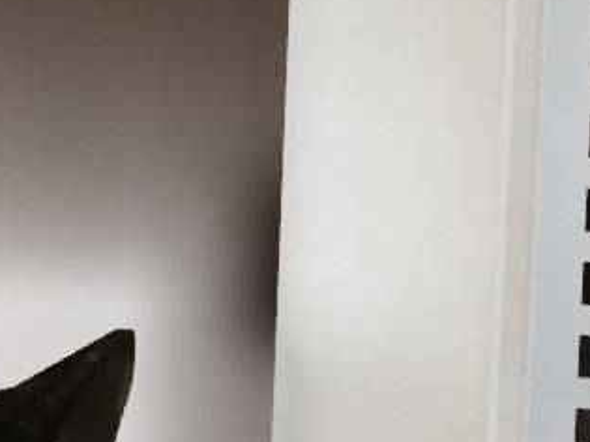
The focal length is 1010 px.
dist the white perforated tray near 424,147 to the spot at 426,429 = 3 centimetres
the spot at 319,396 range from camera = 10 centimetres
true distance the spot at 510,242 to the spot at 371,79 = 3 centimetres
the spot at 484,60 to the spot at 319,396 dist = 4 centimetres
